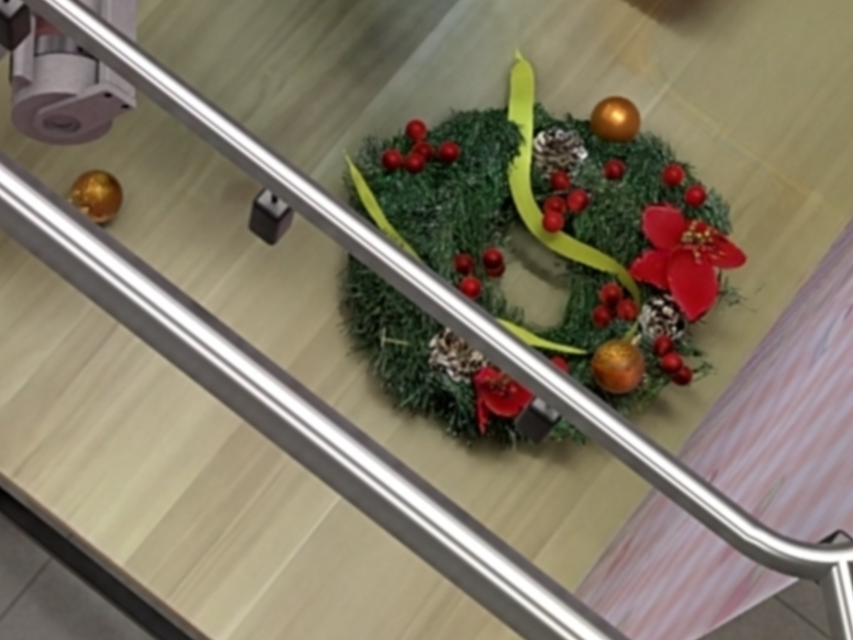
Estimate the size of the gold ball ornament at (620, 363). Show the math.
True size ≈ 3.8 cm
Edges: (592, 367), (644, 361)
Apparent size = sqrt((644 - 592)^2 + (367 - 361)^2) = 52 px
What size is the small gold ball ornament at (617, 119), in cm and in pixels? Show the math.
True size ≈ 3.8 cm
Edges: (590, 119), (641, 119)
Apparent size = 641 - 590 = 51 px
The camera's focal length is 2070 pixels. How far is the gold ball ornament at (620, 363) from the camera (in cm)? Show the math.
Distance = focal length * true size / apparent size = 2070 * 3.8 / 52 = 151.3 cm
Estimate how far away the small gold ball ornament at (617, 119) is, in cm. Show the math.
Distance = focal length * true size / apparent size = 2070 * 3.8 / 51 = 154.2 cm
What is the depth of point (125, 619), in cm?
224.2
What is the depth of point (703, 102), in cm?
167.4
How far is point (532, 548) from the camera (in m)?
1.55
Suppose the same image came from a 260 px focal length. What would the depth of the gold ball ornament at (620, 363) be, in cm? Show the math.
Distance = focal length * true size / apparent size = 260 * 3.8 / 52 = 19.0 cm
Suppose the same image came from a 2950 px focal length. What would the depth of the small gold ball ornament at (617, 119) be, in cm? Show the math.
Distance = focal length * true size / apparent size = 2950 * 3.8 / 51 = 219.8 cm
